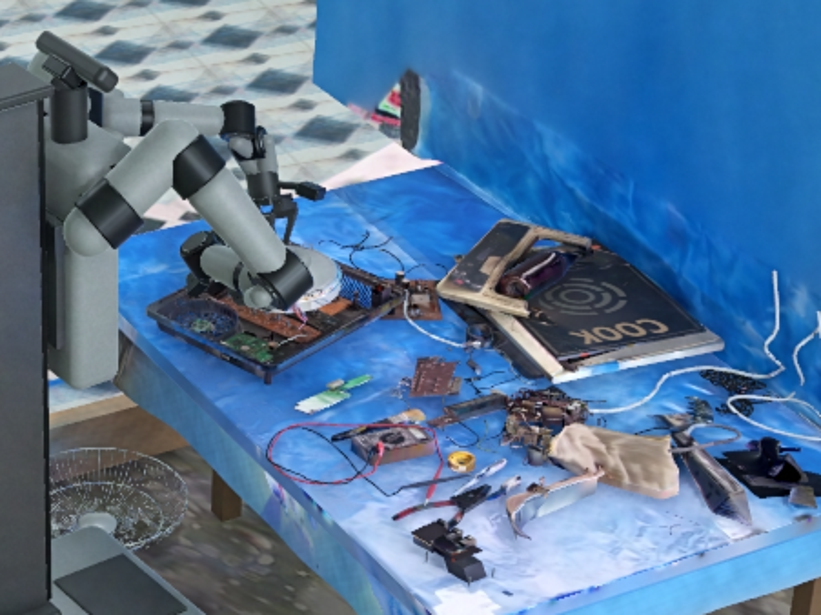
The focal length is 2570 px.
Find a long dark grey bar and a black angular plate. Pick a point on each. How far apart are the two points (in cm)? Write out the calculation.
Long dark grey bar: pixel (725, 503), depth: about 392.5 cm
Black angular plate: pixel (754, 472), depth: about 402.6 cm
Offset in the image plane: about 8.1 cm
Depth offset = 402.6 - 392.5 = 10.1 cm
Distance = sqrt(offset in the image plane^2 + depth offset^2) = sqrt(8.1^2 + 10.1^2) = 12.9 cm
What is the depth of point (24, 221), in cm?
392.5
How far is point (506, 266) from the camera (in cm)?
446.5
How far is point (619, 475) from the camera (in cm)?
399.5
